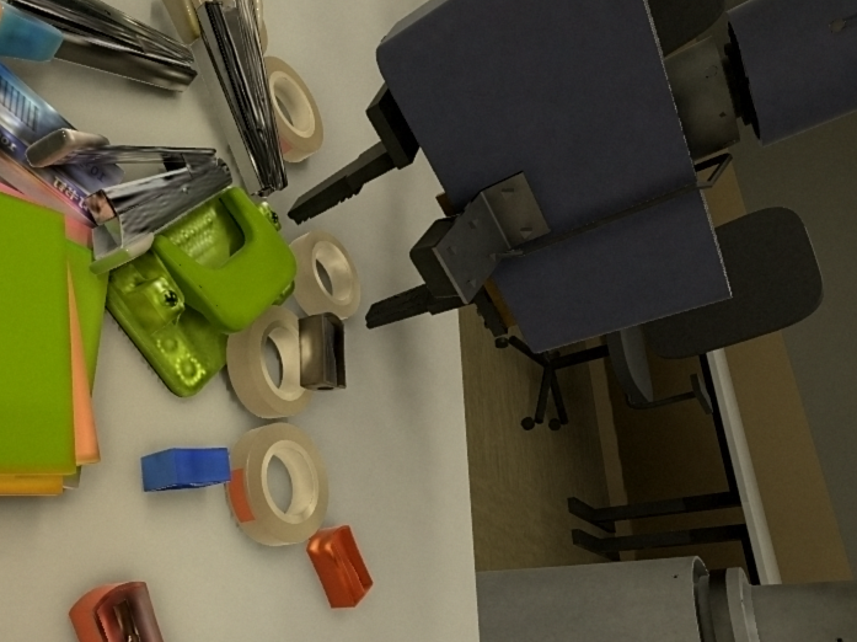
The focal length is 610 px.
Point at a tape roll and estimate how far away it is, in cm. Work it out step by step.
Position in the image: (271, 522)
Opposite edges: (268, 424), (285, 544)
Size in pixels = sqrt((285 - 268)^2 + (544 - 424)^2) = 121 px
Real size ≈ 4.8 cm
Depth = focal length * real size / size in pixels = 610 * 4.8 / 121 = 24.2 cm
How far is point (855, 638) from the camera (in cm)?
48.3
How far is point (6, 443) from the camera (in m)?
0.154
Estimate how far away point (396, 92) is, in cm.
22.1
